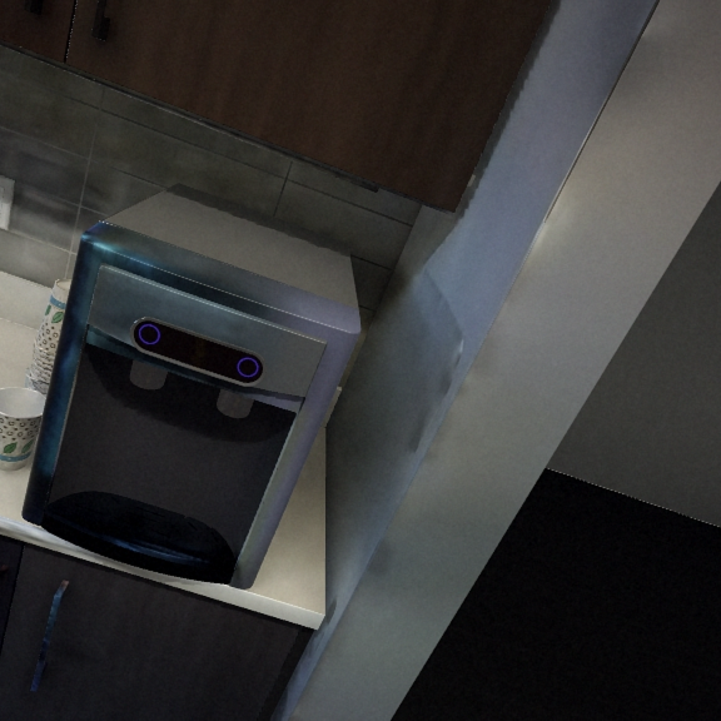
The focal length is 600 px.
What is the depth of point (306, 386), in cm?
76.1
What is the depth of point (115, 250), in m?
0.72
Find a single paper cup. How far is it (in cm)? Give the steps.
Location: (24, 419)
Opposite edges: (16, 387), (16, 470)
Size in the image = 470 - 387 = 83 px
Actual size ≈ 13.4 cm
Distance from the camera = focal length · actual size / size in the image = 600 · 13.4 / 83 = 96.9 cm
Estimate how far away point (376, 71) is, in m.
0.87
